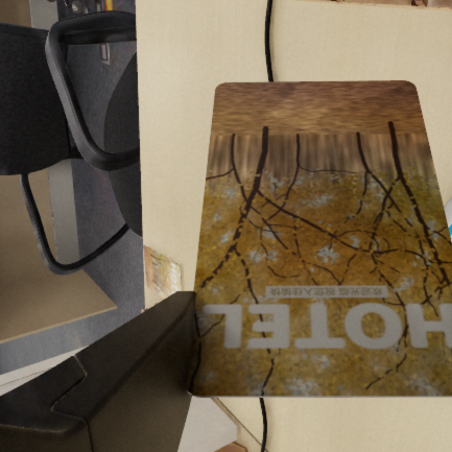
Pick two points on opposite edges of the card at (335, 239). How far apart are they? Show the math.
Real span ≈ 5.4 cm
Edge pixels: (199, 239), (450, 239)
Apparent span = 450 - 199 = 251 px
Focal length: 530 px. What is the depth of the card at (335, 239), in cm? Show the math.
Depth = focal length * real span / apparent span = 530 * 5.4 / 251 = 11.4 cm
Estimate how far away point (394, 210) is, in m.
0.118
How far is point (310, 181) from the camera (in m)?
0.123
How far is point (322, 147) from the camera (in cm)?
13.0
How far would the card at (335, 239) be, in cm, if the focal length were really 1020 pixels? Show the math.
Depth = focal length * real span / apparent span = 1020 * 5.4 / 251 = 21.9 cm
